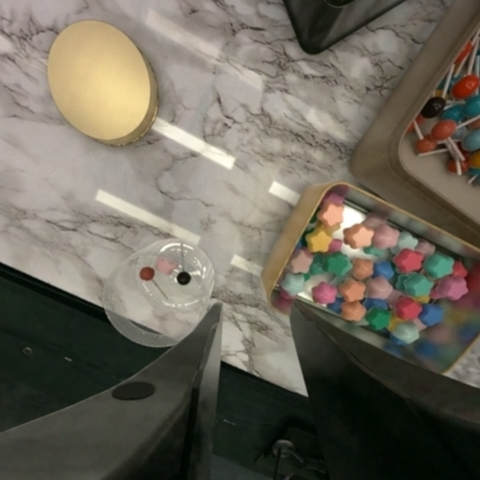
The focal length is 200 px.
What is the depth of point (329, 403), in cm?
7.0
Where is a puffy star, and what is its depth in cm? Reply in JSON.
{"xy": [405, 262], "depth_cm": 18.2}
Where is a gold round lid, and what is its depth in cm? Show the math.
Position in the image: (98, 83)
Opposite edges: (66, 119), (138, 47)
Size in the image = √((138 − 66)² + (119 − 47)²) = 102 px
Physical size ≈ 8.2 cm
Distance from the camera = focal length × physical size / size in the image = 200 × 8.2 / 102 = 16.1 cm
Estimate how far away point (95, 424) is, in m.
0.027
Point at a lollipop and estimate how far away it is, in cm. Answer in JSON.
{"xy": [472, 107], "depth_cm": 15.4}
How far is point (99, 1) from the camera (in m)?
0.159
